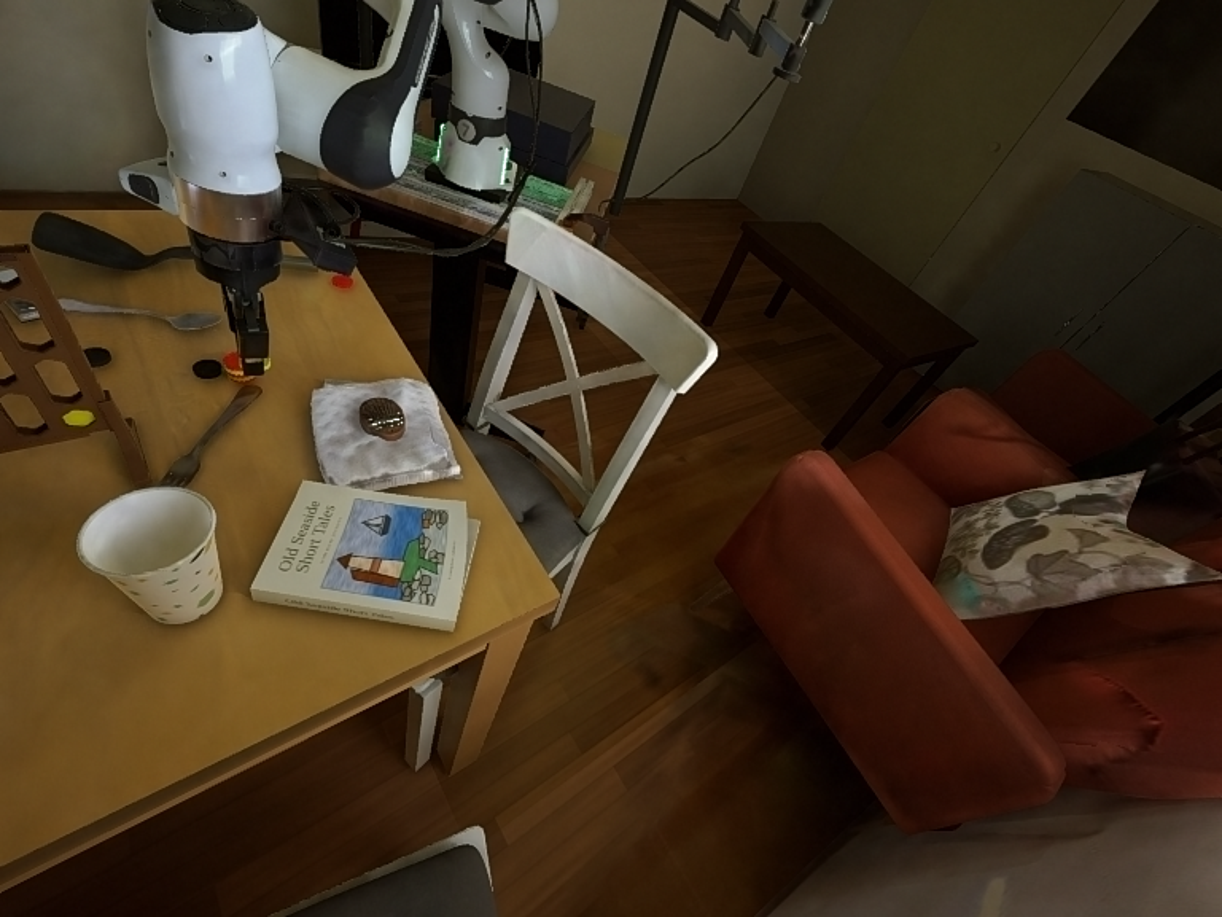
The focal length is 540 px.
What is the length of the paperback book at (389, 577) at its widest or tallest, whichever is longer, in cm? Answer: 19.6 cm
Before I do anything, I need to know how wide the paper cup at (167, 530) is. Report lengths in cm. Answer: 12.2 cm
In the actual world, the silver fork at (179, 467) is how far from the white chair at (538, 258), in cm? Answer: 59.3 cm
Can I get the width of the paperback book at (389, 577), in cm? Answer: 13.4 cm
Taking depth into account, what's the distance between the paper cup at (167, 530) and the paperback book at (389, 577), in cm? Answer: 19.7 cm
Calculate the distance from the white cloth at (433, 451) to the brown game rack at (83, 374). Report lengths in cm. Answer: 33.2 cm
